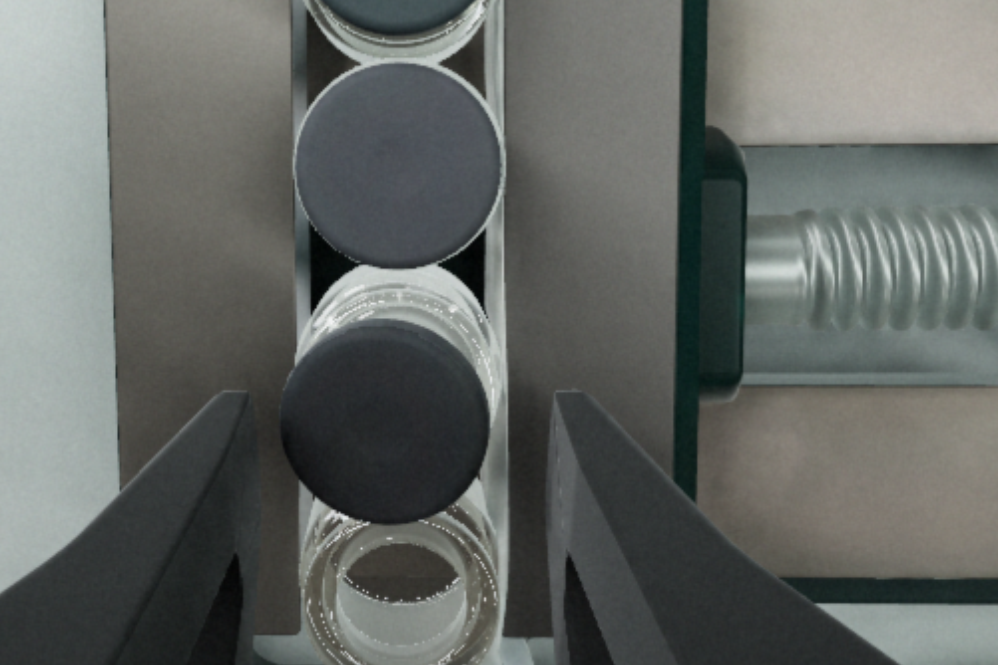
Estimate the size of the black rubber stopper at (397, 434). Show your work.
True size ≈ 1.9 cm
Endpoints: (310, 347), (459, 496)
Size in pixels = √((459 - 310)² + (496 - 347)²) = 211 px
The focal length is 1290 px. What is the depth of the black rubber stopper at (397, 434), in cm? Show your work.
Distance = focal length · true size / size in pixels = 1290 · 1.9 / 211 = 11.6 cm
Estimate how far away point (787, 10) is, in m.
0.146
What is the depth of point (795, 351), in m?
0.177
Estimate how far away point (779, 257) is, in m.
0.137
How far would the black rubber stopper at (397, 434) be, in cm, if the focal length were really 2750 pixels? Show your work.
Distance = focal length · true size / size in pixels = 2750 · 1.9 / 211 = 24.8 cm
